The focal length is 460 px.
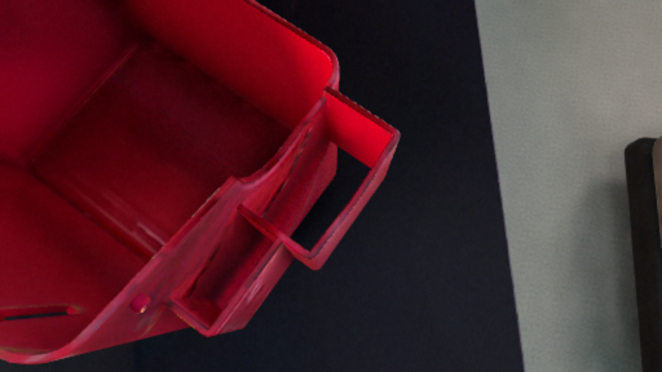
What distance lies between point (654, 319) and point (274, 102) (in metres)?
0.909

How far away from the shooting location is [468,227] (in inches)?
9.95

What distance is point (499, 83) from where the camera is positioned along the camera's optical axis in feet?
3.545

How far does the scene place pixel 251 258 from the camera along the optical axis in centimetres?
19.7

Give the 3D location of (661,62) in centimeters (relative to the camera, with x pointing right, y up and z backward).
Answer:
(77.8, 29.1, -108.9)

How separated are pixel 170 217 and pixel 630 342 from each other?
1.017 meters

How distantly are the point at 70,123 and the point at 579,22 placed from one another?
1191 millimetres

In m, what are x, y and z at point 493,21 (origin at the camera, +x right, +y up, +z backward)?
(0.393, 0.400, -1.122)

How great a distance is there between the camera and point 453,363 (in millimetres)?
235

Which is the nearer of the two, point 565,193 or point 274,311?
point 274,311

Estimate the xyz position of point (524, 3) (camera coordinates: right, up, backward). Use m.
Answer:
(0.474, 0.448, -1.133)

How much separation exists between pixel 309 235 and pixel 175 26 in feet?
0.419

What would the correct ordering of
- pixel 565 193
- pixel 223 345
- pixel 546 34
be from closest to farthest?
pixel 223 345 < pixel 565 193 < pixel 546 34

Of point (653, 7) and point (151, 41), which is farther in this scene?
point (653, 7)

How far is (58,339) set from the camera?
4.43 inches

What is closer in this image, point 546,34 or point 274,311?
point 274,311

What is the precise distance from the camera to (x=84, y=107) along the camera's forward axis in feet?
0.886

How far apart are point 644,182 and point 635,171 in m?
0.031

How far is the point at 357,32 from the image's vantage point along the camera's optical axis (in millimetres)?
283

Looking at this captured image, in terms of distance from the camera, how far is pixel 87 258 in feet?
0.608

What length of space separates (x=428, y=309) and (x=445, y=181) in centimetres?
7.1

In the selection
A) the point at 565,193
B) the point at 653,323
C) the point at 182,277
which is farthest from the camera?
the point at 565,193

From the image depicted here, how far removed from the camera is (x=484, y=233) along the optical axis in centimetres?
25.2
